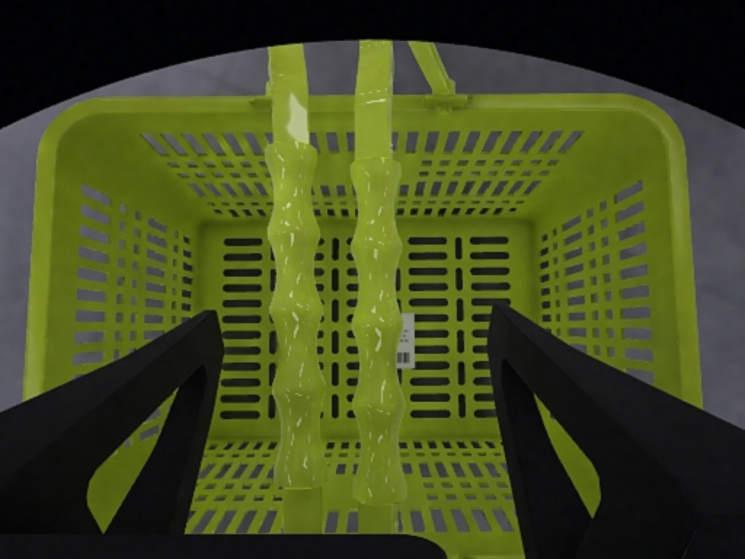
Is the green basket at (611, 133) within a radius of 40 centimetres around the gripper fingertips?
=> yes
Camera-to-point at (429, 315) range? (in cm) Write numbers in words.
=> forty-four centimetres
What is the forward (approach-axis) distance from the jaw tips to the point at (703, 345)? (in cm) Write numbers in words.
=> twenty-three centimetres
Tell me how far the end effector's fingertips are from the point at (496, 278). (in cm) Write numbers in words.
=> thirty-three centimetres
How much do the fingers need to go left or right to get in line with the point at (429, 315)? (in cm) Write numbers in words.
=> five centimetres right
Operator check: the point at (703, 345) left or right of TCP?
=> right
